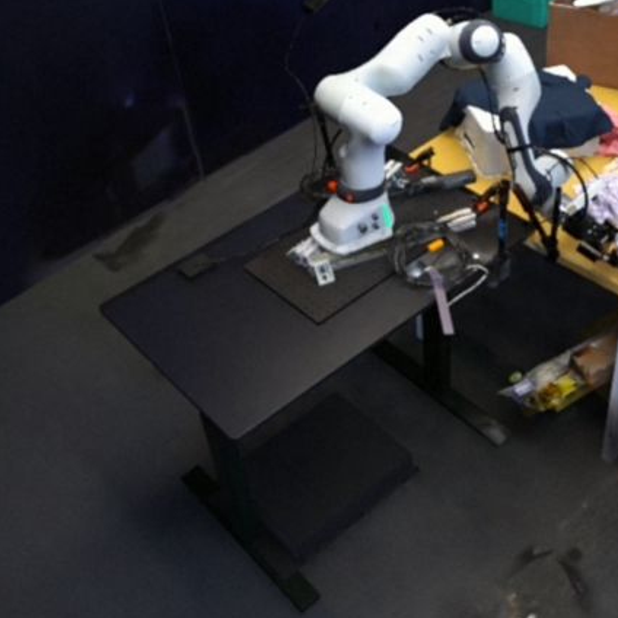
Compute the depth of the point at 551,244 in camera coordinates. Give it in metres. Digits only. 2.10
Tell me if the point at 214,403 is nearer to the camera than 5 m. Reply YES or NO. YES
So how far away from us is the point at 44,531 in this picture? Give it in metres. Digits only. 2.89
